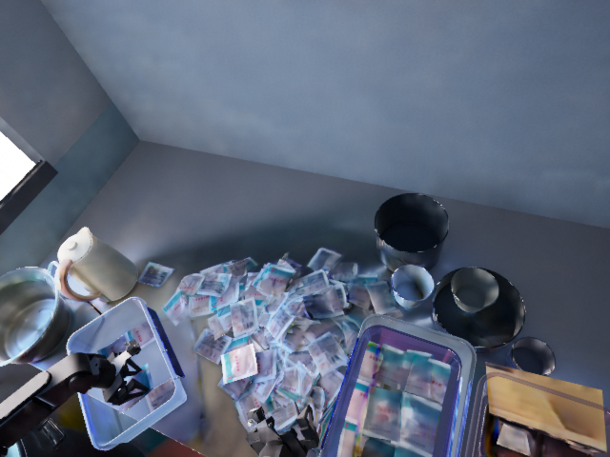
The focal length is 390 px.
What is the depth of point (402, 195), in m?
1.174
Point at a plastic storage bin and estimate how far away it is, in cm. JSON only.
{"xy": [354, 367], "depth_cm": 93.5}
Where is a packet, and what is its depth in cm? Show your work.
Position in the image: (324, 307)
Edge pixels: (307, 310), (339, 300)
Size in the image = sqrt((339 - 307)**2 + (310 - 300)**2) = 34 px
Real size ~ 9.9 cm
Distance = focal length * real size / size in the image = 390 * 9.9 / 34 = 113.6 cm
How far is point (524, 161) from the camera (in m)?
1.079
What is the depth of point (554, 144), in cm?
100.1
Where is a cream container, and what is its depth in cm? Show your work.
Position in the image: (108, 272)
Edge pixels: (59, 249), (122, 297)
Size in the image = sqrt((122 - 59)**2 + (297 - 249)**2) = 79 px
Real size ~ 24.9 cm
Distance = focal length * real size / size in the image = 390 * 24.9 / 79 = 122.9 cm
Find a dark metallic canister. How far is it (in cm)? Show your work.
Position in the image: (410, 242)
Edge pixels: (375, 233), (447, 231)
Size in the image = sqrt((447 - 375)**2 + (233 - 231)**2) = 72 px
Real size ~ 21.5 cm
Distance = focal length * real size / size in the image = 390 * 21.5 / 72 = 116.5 cm
